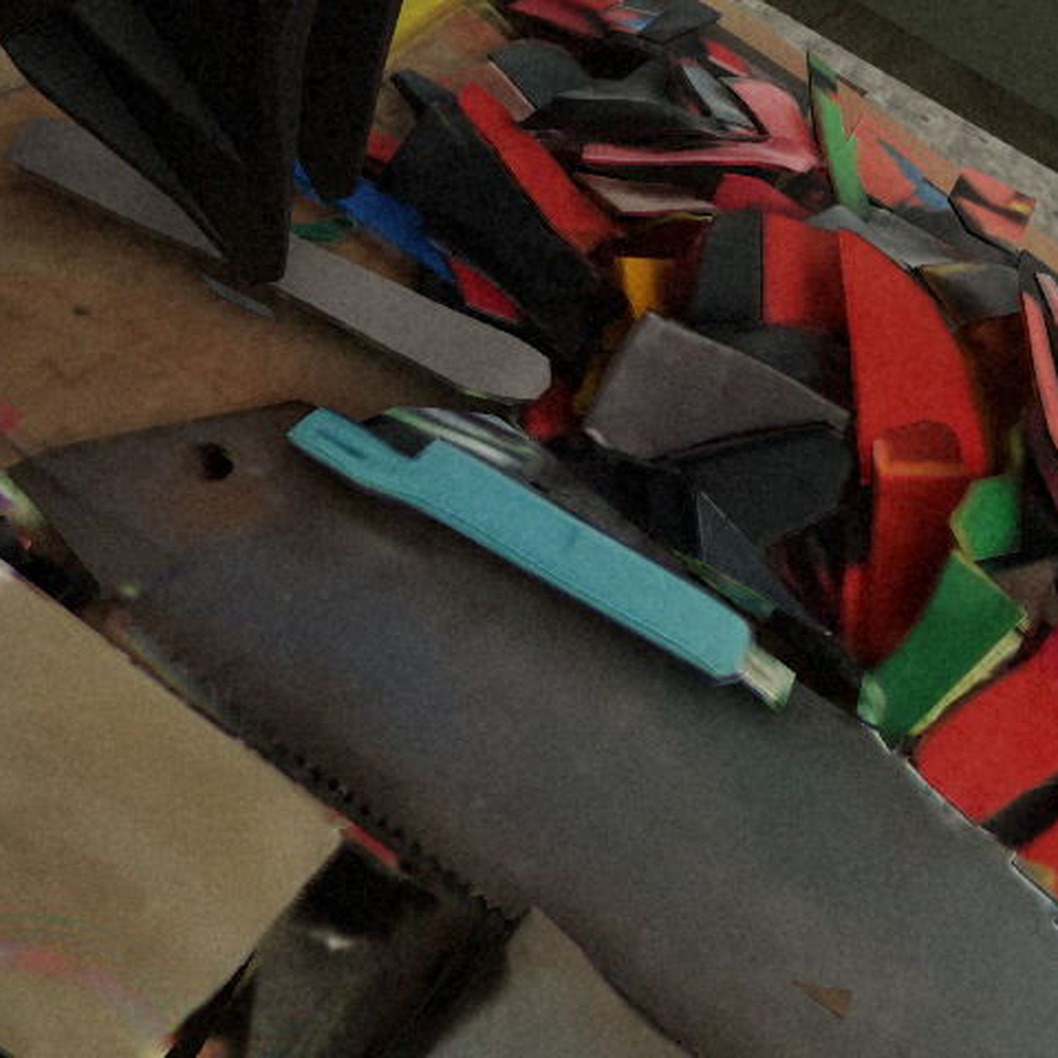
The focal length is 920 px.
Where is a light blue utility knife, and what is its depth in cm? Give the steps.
Location: (726, 653)
Opposite edges: (310, 413), (793, 678)
Apparent size = √((793 − 310)² + (678 − 413)²) = 551 px
Physical size ≈ 13.8 cm
Distance = focal length × physical size / apparent size = 920 × 13.8 / 551 = 23.0 cm
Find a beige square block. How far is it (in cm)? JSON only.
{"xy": [51, 792], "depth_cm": 15.8}
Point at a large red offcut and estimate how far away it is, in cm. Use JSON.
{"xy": [902, 375], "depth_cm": 26.9}
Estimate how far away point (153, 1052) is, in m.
0.146
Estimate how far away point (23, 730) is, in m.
0.161
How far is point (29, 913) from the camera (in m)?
0.148
